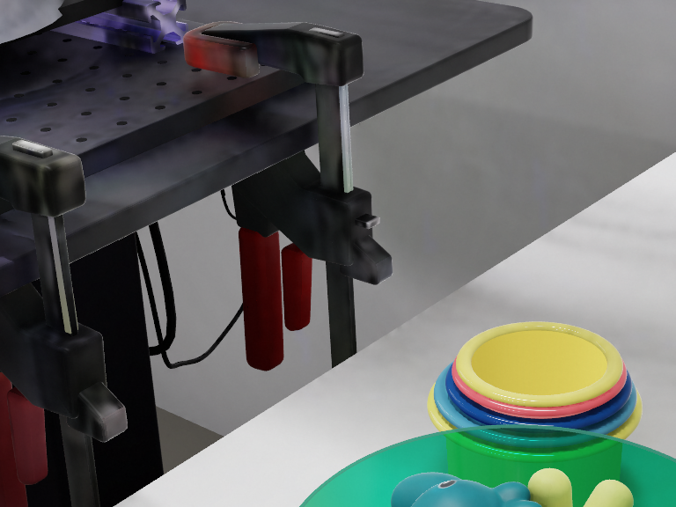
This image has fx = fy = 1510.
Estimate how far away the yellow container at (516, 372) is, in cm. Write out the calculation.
True size ≈ 6.5 cm
Edges: (455, 363), (622, 363)
Size in the image = 622 - 455 = 167 px
Distance = focal length · true size / size in the image = 1510 · 6.5 / 167 = 58.8 cm
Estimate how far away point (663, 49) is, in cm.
123.1
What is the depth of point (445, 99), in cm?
140.3
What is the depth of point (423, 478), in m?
0.49
